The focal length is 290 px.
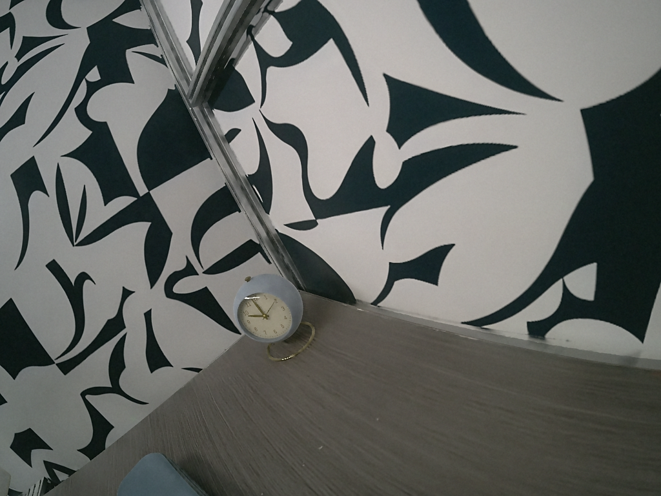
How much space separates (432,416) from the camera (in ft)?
0.600

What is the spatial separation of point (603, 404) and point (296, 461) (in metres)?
0.242

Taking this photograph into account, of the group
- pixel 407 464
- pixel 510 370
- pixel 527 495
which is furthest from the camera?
pixel 510 370

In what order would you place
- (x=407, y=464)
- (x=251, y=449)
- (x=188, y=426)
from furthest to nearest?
(x=188, y=426)
(x=251, y=449)
(x=407, y=464)

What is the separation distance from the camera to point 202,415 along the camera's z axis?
29.4 centimetres

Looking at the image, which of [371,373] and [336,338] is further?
[336,338]

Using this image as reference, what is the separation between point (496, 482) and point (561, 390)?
81 millimetres

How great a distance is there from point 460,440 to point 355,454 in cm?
8.1

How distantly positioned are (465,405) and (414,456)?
0.054 meters

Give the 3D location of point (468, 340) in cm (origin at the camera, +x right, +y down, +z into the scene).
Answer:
(12.7, 8.6, 23.3)

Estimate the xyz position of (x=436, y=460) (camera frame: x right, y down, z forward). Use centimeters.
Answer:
(7.3, 14.6, 14.9)

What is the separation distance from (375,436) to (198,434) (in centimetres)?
21.9

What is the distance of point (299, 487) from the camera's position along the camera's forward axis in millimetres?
168

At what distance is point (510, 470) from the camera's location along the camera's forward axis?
0.114 m

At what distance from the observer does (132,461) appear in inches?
9.58

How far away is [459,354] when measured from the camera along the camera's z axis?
8.84 inches

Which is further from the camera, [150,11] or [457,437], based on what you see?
[150,11]

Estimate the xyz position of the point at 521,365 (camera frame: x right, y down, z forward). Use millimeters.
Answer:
(153, 94, 179)

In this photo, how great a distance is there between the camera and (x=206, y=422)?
279 millimetres

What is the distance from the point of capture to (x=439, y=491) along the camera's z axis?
0.126 m

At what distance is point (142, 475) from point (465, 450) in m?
0.292

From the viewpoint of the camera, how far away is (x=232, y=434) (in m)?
0.248
